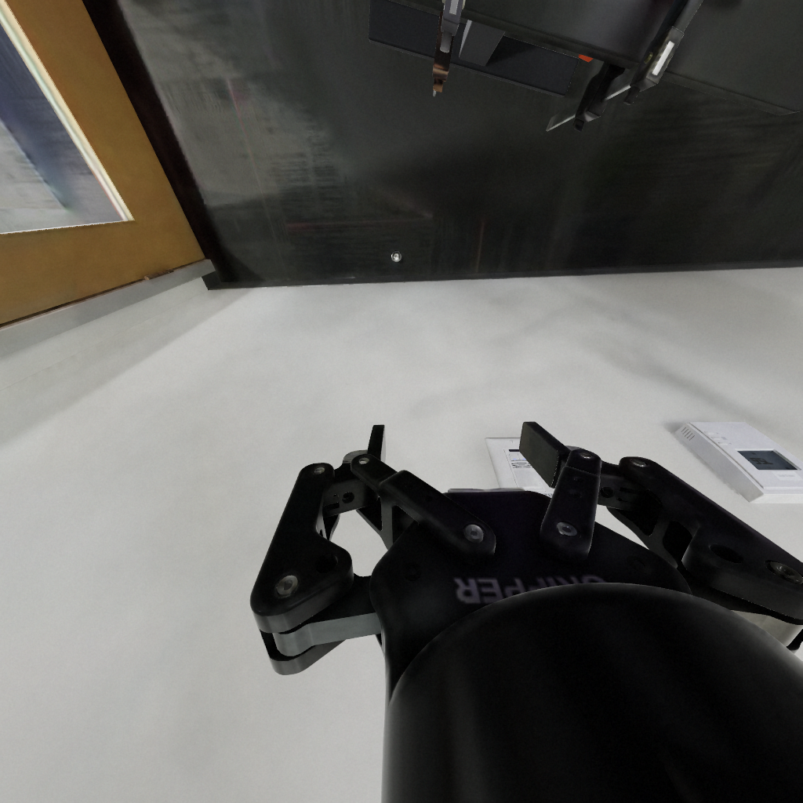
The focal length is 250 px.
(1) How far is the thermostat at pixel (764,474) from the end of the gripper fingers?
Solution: 44 cm
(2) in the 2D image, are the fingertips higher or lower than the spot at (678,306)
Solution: Lower
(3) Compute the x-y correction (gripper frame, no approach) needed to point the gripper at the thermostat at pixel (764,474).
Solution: 41 cm to the right; 11 cm down
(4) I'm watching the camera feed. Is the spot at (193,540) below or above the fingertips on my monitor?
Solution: Below
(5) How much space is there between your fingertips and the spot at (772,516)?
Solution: 43 cm
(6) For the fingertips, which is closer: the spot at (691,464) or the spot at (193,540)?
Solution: The spot at (193,540)
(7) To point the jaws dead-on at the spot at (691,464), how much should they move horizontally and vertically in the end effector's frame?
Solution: 37 cm to the right; 13 cm down
